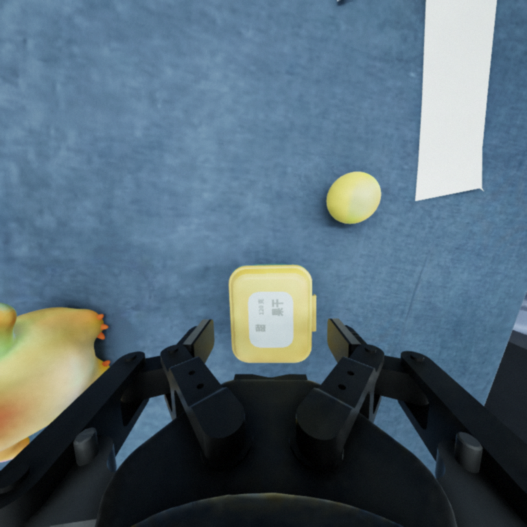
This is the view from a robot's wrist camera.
How far across, left or right, is the white bookmark @ [443, 76] from the jaws?
=> right: 18.0 cm
Before approaching the yellow ball @ [350, 189], how far must I move horizontally and vertically to be lined up?
=> right: 7.3 cm and up: 11.3 cm
how far ahead along the gripper direction is the white bookmark @ [443, 76]
=> about 8.5 cm
What left-right shift would put the TCP in line with the surface at [156, 84]?
=> left: 12.5 cm
How far to the left or right of where the gripper is pointing is the surface at [226, 367]?
=> left: 5.7 cm
Where's the surface at [20, 114] relative to the claw, left or right?
=> left
